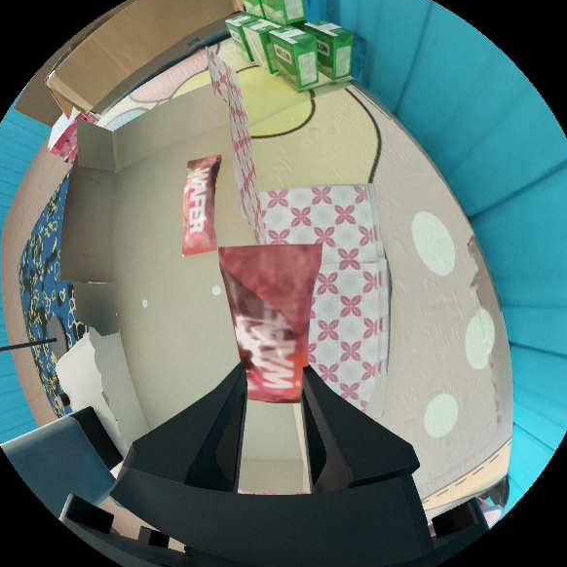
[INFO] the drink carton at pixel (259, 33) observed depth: 5.1 in
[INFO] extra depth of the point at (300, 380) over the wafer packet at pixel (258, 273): 0.9 in
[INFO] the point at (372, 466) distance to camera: 1.4 in
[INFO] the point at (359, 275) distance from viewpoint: 6.8 in
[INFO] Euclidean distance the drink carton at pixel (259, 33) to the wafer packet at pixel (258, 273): 10.7 in
